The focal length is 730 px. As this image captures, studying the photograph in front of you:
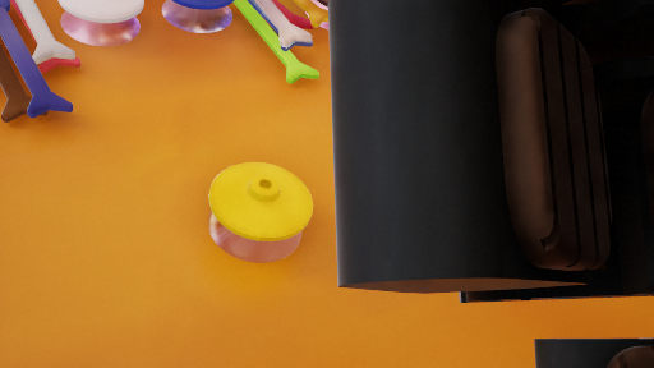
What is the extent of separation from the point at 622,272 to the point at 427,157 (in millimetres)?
30

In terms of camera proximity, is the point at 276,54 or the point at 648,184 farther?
the point at 276,54

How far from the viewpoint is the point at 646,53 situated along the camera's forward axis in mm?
75

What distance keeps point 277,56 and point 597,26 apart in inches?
6.76

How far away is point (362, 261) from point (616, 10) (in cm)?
3.8

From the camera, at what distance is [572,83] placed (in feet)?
0.17

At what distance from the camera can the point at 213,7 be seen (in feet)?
0.74

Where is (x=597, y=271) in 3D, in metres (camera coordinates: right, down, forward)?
(0.024, 0.008, 0.064)

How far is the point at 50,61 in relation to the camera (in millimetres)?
202

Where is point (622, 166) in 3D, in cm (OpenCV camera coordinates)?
(2.6, -0.2, 6.4)

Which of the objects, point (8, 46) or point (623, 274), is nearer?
point (623, 274)

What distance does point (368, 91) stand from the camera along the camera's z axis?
0.148 feet

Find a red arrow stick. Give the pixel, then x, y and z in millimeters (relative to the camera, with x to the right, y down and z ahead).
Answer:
(64, 61), at (-73, -34, 204)

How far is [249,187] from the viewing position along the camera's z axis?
168mm

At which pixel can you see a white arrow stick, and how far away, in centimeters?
[50, 46], 20.2 centimeters

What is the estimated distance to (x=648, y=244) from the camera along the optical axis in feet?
0.20

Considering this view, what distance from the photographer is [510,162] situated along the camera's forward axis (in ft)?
0.15

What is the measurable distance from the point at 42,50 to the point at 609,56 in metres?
0.17

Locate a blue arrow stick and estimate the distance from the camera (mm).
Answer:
(46, 102), 186 mm

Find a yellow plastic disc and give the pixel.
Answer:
[259, 199]

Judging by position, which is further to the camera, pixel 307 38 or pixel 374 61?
pixel 307 38
